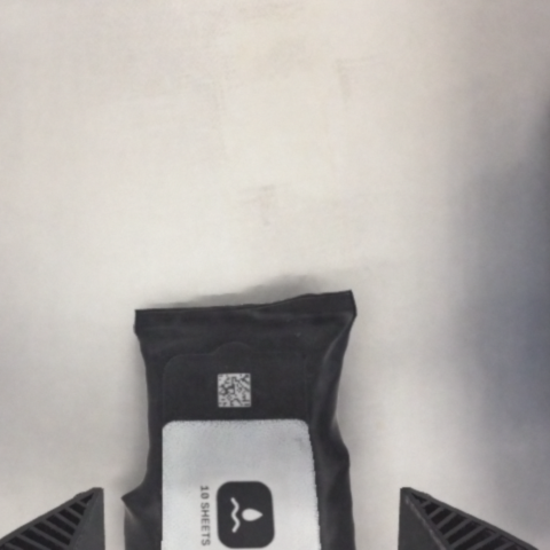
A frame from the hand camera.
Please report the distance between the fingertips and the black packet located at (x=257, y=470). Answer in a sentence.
The gap between the jaw tips and the black packet located at (x=257, y=470) is about 1.2 cm.
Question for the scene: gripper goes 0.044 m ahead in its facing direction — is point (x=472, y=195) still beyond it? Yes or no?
yes
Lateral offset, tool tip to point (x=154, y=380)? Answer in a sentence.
With respect to the gripper tips, the lateral displacement of point (x=154, y=380) is 3.4 cm to the left.
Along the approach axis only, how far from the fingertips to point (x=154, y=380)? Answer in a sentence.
The approach-axis offset between the TCP and point (x=154, y=380) is 2.8 cm.
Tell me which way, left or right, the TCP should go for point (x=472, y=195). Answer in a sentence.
Horizontally, point (x=472, y=195) is offset from the gripper to the right.
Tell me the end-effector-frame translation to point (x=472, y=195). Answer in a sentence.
Using the gripper's own axes, the move from the fingertips to point (x=472, y=195) is 9.6 cm to the right, 10.1 cm up and 5.5 cm forward.
